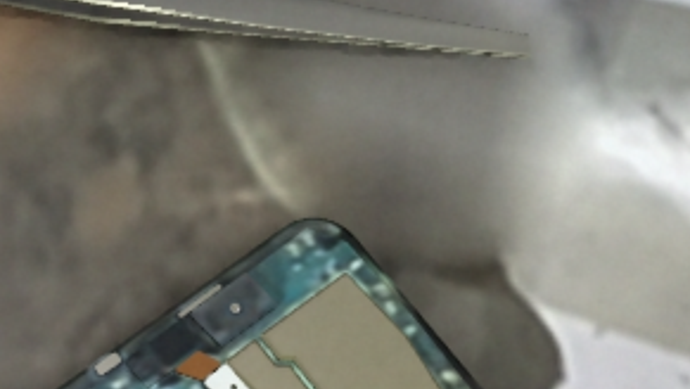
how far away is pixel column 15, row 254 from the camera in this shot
8.3in
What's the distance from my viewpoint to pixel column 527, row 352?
8.7in
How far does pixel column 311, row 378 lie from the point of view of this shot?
8.1in
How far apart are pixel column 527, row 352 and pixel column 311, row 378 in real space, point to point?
1.5in
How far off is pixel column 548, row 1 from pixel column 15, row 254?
4.4in
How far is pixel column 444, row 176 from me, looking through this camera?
9.1in
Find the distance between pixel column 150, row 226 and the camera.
8.6in
